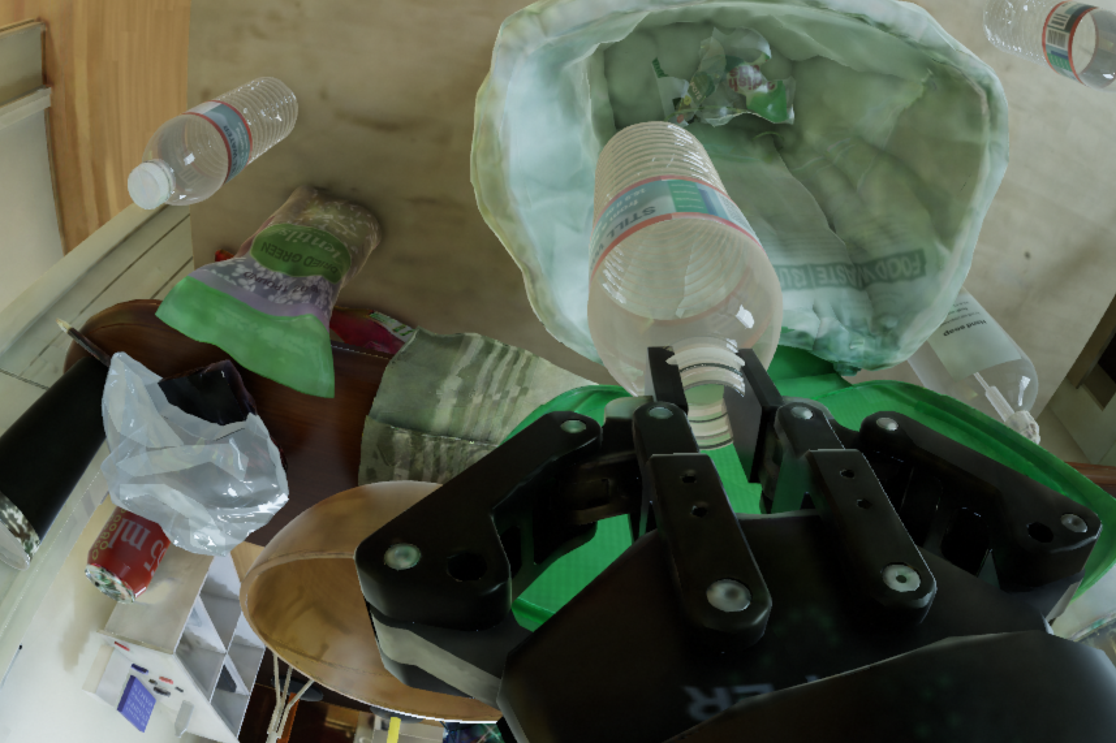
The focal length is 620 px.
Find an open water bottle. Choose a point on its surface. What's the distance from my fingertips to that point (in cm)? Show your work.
Where the fingertips would meet: pixel (695, 380), depth: about 17.3 cm
Open water bottle: pixel (668, 292), depth: about 16.8 cm
Ahead = object depth - fingertip depth = 16.8 - 17.3 = -0.5 cm
Right of the fingertips: about -0.9 cm
Down from the fingertips: about -2.5 cm
Total distance = sqrt(ahead^2 + right^2 + down^2) = sqrt((-0.5)^2 + (-0.9)^2 + (-2.5)^2) = 2.7 cm
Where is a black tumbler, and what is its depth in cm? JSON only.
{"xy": [7, 482], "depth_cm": 30.3}
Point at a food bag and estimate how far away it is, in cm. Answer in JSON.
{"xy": [261, 293], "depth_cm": 38.9}
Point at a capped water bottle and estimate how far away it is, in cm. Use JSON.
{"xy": [248, 119], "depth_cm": 39.3}
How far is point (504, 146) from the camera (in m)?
0.285
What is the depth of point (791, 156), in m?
0.465
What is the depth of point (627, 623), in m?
0.075
